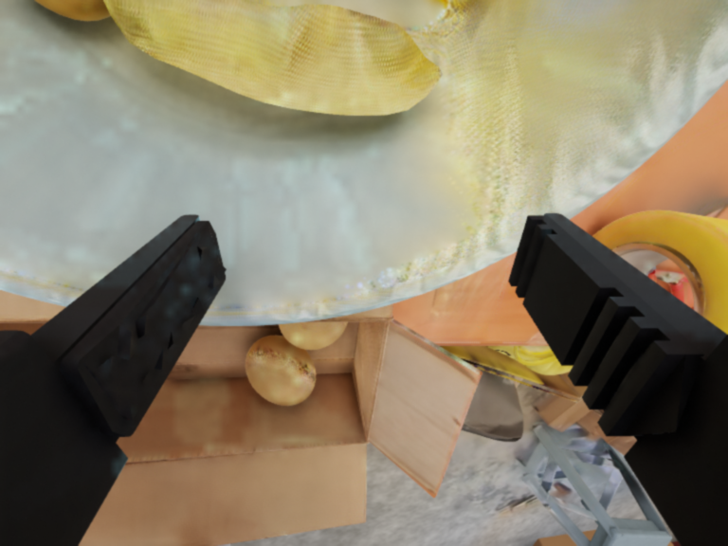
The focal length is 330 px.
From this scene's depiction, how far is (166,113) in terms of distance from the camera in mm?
165

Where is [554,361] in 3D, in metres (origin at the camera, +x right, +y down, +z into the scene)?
(0.350, 0.163, 0.604)

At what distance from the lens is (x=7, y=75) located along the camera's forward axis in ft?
0.401

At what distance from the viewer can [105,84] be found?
0.152 meters

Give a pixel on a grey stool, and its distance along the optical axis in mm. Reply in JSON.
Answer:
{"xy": [616, 534], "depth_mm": 1368}

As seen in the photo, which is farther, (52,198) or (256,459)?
(256,459)

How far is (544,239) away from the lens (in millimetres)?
61

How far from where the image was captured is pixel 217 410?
0.795ft

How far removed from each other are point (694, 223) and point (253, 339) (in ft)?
0.993

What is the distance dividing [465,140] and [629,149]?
61 millimetres

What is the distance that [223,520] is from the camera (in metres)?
0.212

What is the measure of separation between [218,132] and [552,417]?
5.775 feet

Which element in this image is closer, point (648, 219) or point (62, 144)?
point (62, 144)

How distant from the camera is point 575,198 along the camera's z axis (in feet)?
0.389

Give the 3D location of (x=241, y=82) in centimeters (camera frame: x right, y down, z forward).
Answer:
(-5.2, -8.0, 13.9)

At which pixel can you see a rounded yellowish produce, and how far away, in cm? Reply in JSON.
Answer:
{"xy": [280, 370], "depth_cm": 23.1}

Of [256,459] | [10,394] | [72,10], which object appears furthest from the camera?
[256,459]

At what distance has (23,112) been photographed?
120 mm

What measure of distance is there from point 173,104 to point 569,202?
19.0 cm
